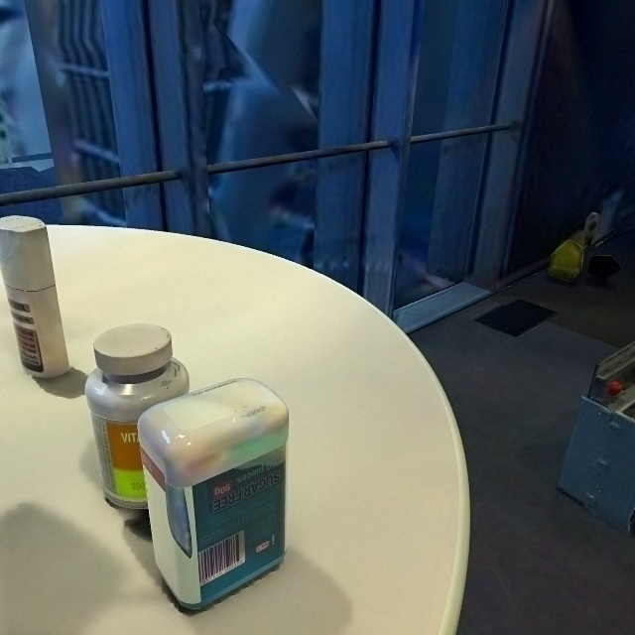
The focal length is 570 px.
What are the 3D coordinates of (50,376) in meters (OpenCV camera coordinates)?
(-0.205, 0.045, 0.442)

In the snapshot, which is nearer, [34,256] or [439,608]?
[439,608]

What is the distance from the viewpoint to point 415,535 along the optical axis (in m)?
0.309

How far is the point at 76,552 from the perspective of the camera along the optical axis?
29.3cm

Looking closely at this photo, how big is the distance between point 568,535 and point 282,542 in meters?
1.701

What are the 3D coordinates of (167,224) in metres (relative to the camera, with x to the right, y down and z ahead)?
(-0.504, -0.311, 1.927)

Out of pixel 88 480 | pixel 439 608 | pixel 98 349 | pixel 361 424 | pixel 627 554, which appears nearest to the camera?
pixel 439 608

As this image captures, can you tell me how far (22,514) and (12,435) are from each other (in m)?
0.081

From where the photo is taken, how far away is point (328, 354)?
1.612 feet

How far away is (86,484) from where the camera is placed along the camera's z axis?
33.8 cm

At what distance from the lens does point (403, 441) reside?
0.384 meters

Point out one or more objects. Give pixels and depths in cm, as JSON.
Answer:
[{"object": "white container", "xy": [46, 352], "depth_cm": 43.3}]

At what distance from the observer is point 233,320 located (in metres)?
0.548

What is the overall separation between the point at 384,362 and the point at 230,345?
5.28 inches

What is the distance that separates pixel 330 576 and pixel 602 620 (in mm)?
1515

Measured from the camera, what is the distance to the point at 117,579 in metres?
0.278

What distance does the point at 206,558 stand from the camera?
0.249 meters

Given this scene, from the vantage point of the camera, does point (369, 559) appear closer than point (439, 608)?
No
